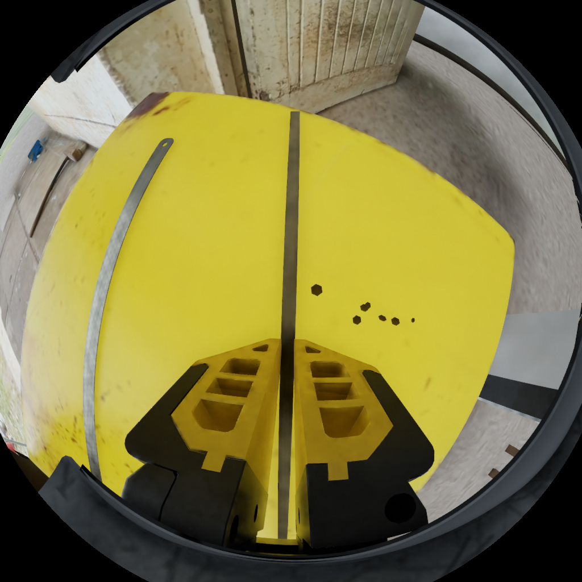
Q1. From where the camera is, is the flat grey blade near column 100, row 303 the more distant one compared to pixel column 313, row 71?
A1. no

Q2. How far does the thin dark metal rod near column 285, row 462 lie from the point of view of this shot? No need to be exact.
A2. 9 cm

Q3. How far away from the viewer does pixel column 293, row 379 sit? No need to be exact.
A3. 9 cm

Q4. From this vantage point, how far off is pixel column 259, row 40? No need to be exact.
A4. 27 cm

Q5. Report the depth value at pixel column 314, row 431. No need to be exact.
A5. 4 cm

